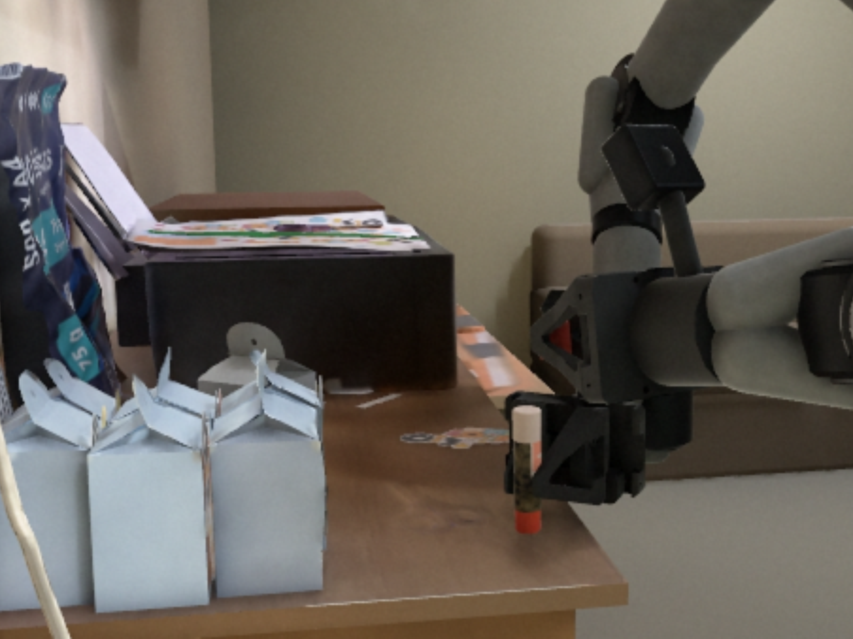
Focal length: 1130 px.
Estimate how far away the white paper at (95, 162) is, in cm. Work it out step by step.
Real size ≈ 14.6 cm
Endpoints: (67, 122), (135, 220)
Size in pixels = √((135 − 67)² + (220 − 122)²) = 119 px
Distance from the camera = focal length × real size ÷ size in pixels = 1130 × 14.6 ÷ 119 = 138.6 cm
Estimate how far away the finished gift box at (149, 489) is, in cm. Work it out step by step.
Real size ≈ 12.8 cm
Endpoints: (147, 388), (153, 608)
Size in pixels = √((153 − 147)² + (608 − 388)²) = 220 px
Distance from the camera = focal length × real size ÷ size in pixels = 1130 × 12.8 ÷ 220 = 65.7 cm
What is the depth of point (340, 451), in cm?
97.8
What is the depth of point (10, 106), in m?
1.001
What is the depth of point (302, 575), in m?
0.669
